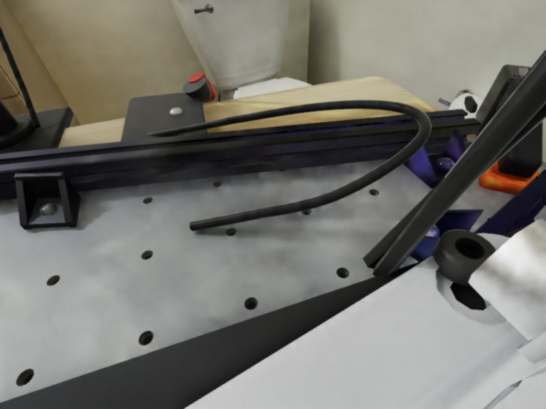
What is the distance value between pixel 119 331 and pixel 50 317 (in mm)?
31

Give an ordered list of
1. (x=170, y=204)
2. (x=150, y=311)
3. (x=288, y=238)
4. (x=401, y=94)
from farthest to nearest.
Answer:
(x=401, y=94), (x=170, y=204), (x=288, y=238), (x=150, y=311)

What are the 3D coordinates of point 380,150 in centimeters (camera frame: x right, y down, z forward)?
(6.7, -3.4, 17.6)

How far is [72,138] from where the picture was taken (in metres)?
0.24

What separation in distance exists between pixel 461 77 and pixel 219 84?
887 mm

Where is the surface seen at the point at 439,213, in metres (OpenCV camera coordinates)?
(0.037, 0.002, 0.062)

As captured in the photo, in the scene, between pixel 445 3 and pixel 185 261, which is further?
pixel 445 3

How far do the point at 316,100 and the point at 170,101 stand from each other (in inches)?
5.24

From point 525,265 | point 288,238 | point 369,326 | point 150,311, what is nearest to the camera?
point 525,265

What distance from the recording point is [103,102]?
3.936 feet

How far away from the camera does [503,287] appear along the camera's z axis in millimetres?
36

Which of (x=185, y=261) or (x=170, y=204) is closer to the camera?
(x=185, y=261)

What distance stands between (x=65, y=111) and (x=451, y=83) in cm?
109.4

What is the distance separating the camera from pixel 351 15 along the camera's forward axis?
1.20m

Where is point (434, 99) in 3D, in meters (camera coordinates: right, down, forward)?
(0.585, -0.380, 1.019)

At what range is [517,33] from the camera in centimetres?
74.8

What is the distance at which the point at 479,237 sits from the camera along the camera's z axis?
7.1 cm

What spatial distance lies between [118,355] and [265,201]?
93mm

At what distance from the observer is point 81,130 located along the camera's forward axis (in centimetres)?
24.6

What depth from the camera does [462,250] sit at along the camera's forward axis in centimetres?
7.2

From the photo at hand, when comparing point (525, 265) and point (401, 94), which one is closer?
point (525, 265)

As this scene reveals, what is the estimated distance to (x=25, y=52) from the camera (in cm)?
84.9

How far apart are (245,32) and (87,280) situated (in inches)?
47.20
